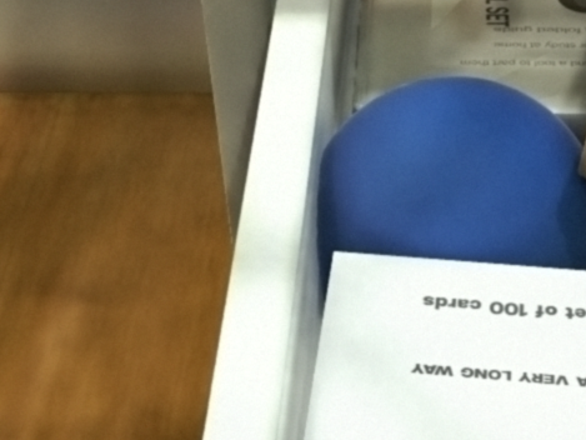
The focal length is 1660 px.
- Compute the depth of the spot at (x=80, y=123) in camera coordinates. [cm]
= 131.3
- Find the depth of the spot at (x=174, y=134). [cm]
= 129.4
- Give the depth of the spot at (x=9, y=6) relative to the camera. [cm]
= 129.2
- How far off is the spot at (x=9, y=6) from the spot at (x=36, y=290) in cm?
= 25.3
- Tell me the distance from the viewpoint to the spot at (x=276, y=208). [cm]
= 32.8
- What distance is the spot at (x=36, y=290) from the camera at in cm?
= 116.3
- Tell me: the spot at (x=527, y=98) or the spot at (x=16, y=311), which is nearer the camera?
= spot at (x=527, y=98)
